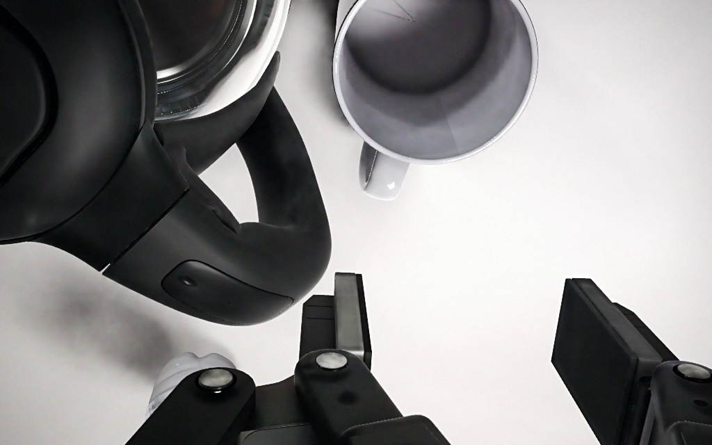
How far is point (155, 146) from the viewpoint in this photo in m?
0.20

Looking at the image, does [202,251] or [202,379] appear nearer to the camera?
[202,379]

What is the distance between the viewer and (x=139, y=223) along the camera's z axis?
201 millimetres

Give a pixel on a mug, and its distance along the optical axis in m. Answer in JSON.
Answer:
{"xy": [461, 102], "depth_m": 0.370}

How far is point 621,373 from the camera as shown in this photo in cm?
13.2

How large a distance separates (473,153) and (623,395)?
0.653ft

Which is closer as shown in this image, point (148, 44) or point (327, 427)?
point (327, 427)

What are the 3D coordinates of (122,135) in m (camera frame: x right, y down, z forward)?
(-0.063, -0.024, 0.193)

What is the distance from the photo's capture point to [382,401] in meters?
0.11

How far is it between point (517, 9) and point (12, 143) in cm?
20.0

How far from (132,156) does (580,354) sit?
127mm

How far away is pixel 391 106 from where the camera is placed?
37.7cm

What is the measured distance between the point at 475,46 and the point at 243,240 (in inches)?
8.81

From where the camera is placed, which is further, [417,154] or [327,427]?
[417,154]

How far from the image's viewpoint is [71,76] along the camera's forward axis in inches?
7.09

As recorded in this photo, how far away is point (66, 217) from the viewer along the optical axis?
206 millimetres

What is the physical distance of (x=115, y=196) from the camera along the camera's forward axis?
20.1 centimetres

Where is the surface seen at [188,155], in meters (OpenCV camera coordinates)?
(-0.054, -0.022, 0.229)
